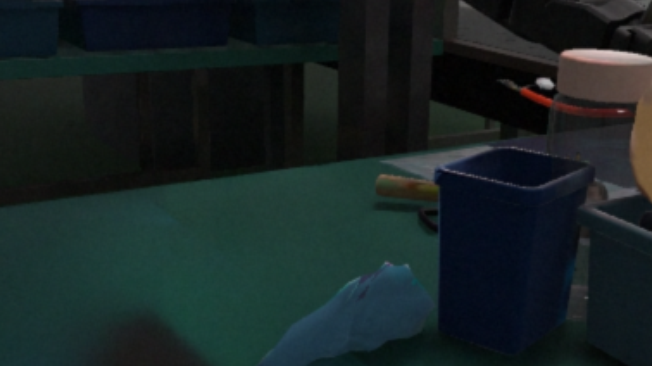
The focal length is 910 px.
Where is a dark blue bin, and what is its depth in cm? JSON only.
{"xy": [513, 225], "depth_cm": 54.0}
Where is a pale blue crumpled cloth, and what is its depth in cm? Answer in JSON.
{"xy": [392, 287], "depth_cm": 53.8}
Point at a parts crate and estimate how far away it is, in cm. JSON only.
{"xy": [92, 14], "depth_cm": 155.9}
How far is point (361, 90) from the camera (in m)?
1.482
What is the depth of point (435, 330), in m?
0.604
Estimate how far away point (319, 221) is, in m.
0.799
